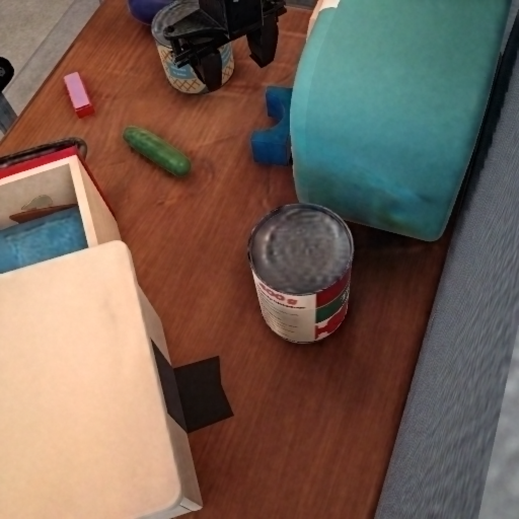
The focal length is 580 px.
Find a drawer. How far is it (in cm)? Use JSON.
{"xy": [43, 193], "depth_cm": 40.4}
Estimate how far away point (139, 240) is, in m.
0.456
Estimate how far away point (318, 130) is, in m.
0.340
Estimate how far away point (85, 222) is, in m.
0.364
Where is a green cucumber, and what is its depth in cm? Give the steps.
Pixel: (169, 158)
Endpoints: (150, 160), (164, 140)
Size in pixels = √((164 - 150)² + (160 - 140)²) = 24 px
Real size ≈ 2.0 cm
Depth = focal length · real size / size in pixels = 580 · 2.0 / 24 = 48.3 cm
